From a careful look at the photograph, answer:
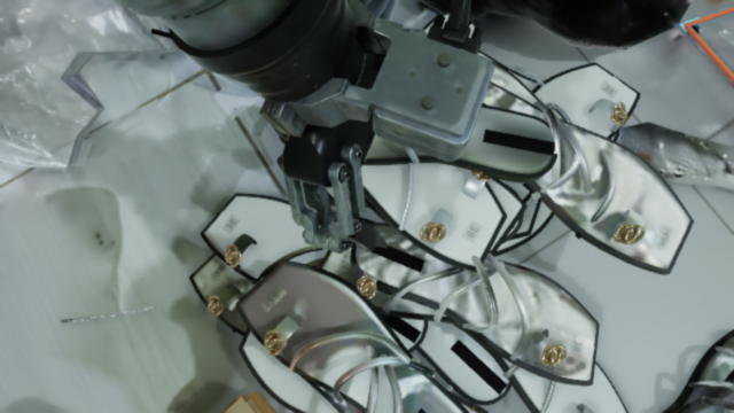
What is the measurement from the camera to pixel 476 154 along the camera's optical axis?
1.461ft

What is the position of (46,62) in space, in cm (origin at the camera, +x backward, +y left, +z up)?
(-55.9, 34.9, 15.7)

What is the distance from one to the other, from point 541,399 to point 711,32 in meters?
0.486

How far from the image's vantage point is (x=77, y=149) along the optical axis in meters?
0.599

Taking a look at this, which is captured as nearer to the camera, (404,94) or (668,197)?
(404,94)

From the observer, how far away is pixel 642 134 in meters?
0.580

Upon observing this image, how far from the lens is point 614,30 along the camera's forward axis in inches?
21.76

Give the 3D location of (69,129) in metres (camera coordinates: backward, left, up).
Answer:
(-0.580, 0.336, 0.087)

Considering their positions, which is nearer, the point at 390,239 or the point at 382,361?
the point at 382,361

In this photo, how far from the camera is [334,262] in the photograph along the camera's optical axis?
0.509 metres

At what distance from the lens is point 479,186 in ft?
1.501

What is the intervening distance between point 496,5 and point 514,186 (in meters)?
0.216

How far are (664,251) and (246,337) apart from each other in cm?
39.0

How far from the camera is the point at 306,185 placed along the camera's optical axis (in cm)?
28.0

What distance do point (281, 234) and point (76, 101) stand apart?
281 mm

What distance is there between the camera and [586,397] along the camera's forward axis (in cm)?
50.7

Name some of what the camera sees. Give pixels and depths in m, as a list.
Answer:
- sandal (600,178): 0.460 m

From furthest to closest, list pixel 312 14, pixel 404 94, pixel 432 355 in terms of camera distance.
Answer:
pixel 432 355, pixel 404 94, pixel 312 14
